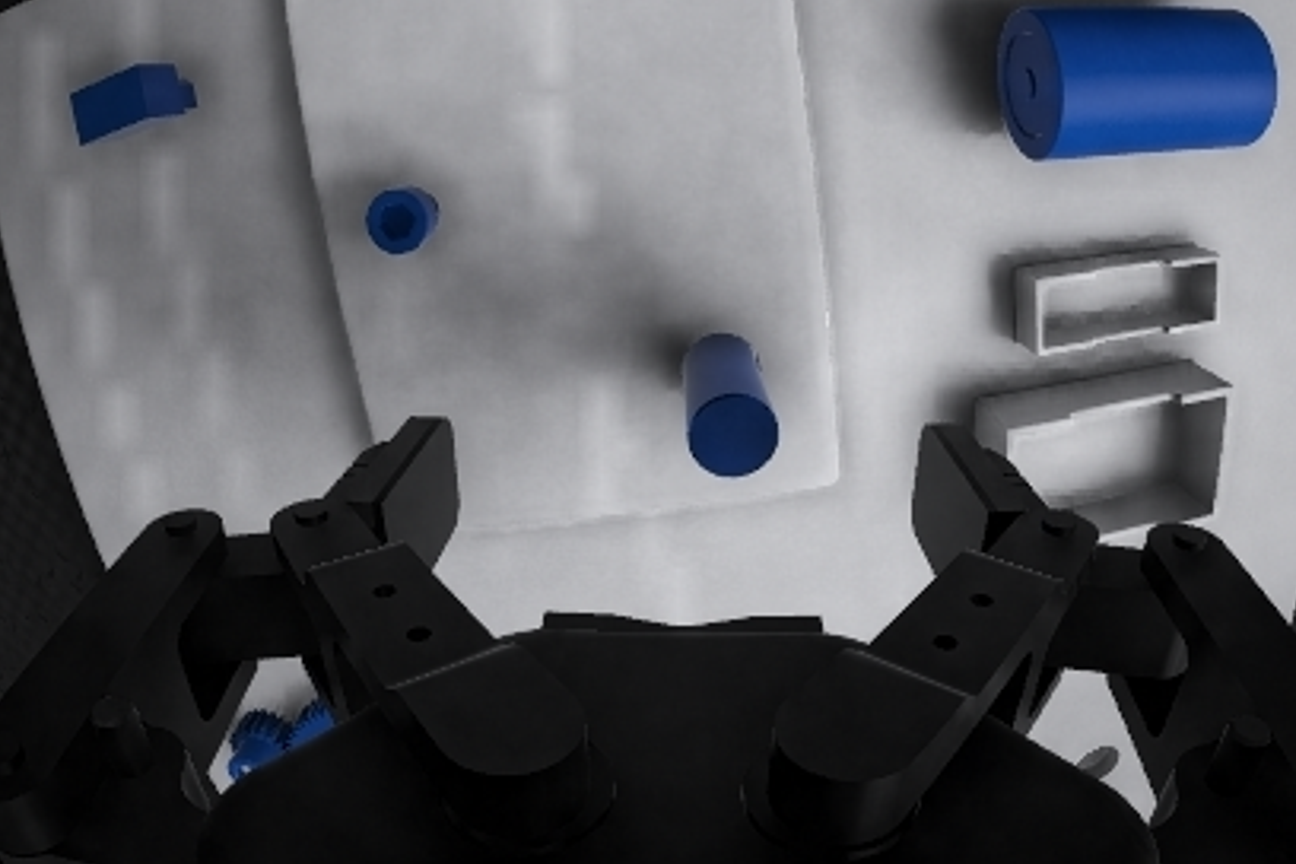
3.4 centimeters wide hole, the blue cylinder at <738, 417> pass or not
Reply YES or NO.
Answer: YES
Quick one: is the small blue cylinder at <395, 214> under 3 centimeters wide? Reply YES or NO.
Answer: YES
